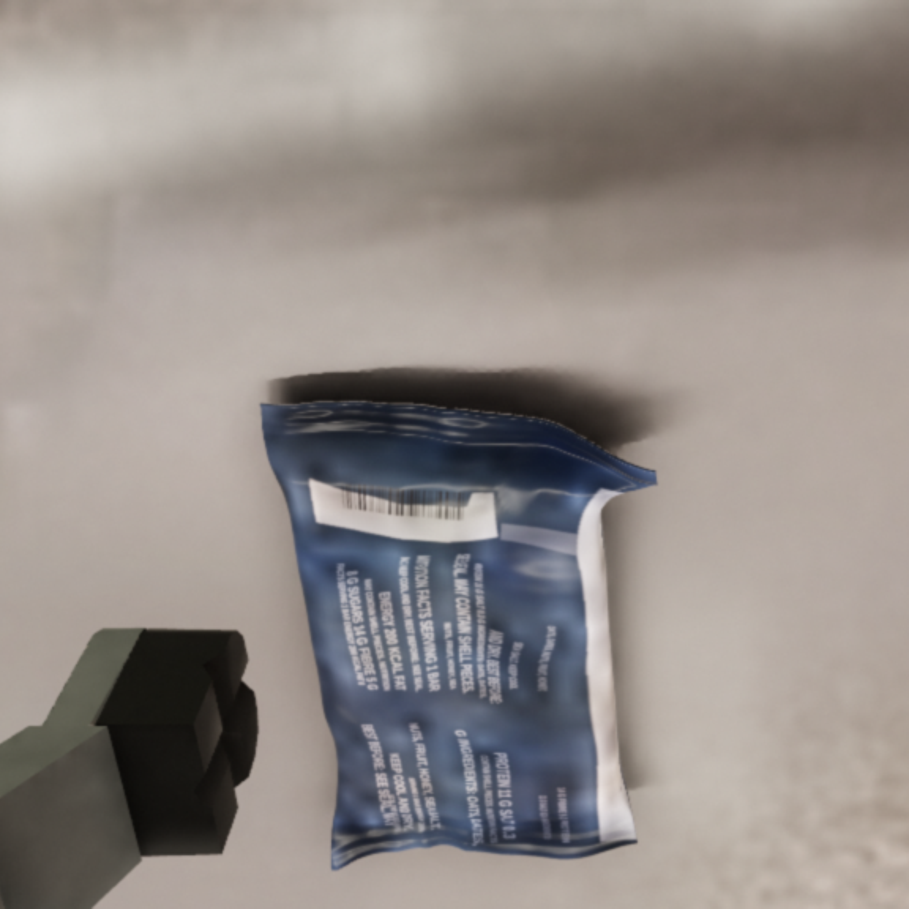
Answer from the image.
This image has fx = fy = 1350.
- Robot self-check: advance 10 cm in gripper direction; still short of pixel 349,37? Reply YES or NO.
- NO
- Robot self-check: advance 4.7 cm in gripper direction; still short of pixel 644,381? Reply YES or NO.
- YES
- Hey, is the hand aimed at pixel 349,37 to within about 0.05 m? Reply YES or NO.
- NO
